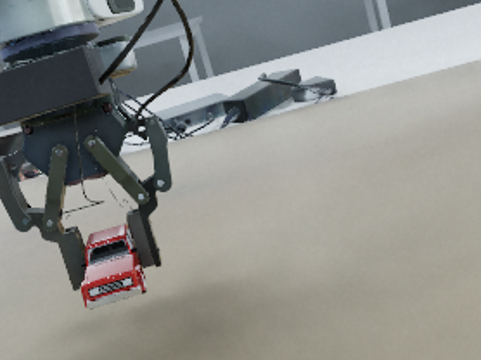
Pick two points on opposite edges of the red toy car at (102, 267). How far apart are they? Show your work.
Actual span ≈ 4.1 cm
Edges: (85, 272), (136, 258)
Apparent span = sqrt((136 - 85)^2 + (272 - 258)^2) = 53 px
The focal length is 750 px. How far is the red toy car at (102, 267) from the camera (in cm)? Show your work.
Depth = focal length * actual span / apparent span = 750 * 4.1 / 53 = 58.0 cm
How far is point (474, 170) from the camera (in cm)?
74.9
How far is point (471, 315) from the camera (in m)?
0.49
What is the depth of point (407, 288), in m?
0.56
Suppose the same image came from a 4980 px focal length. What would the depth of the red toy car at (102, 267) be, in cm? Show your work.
Depth = focal length * actual span / apparent span = 4980 * 4.1 / 53 = 385.2 cm
